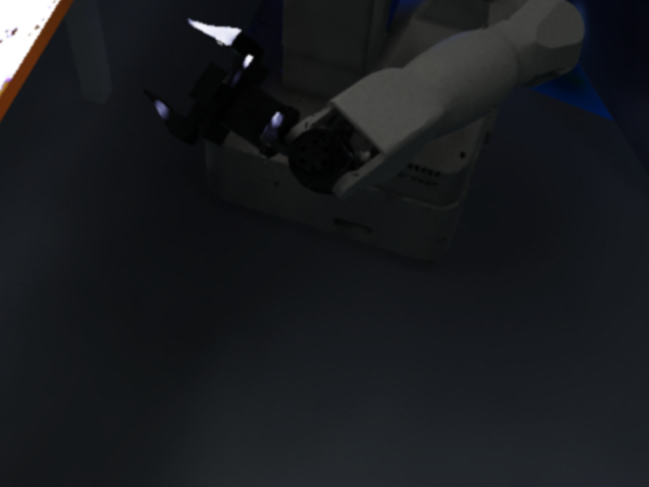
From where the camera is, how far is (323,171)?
1091 millimetres

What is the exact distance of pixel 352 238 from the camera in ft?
6.628

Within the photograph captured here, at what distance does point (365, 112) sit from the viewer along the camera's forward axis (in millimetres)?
1131

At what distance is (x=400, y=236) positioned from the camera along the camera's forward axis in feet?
6.434

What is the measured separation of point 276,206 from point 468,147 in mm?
428

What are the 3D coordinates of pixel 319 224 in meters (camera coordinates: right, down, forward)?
(-0.012, -0.037, 2.019)

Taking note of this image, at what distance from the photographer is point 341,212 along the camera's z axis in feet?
6.419

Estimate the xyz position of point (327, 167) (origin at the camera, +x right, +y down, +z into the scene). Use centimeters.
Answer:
(0.2, -8.0, 108.6)

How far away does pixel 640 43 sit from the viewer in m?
1.902

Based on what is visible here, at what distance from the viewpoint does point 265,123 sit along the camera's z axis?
1.107 m

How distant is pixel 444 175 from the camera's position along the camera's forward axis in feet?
5.804

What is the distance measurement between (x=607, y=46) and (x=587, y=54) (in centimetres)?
5.8

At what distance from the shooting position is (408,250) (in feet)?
6.534

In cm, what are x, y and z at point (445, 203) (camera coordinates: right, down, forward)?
(21.2, -7.1, 184.5)
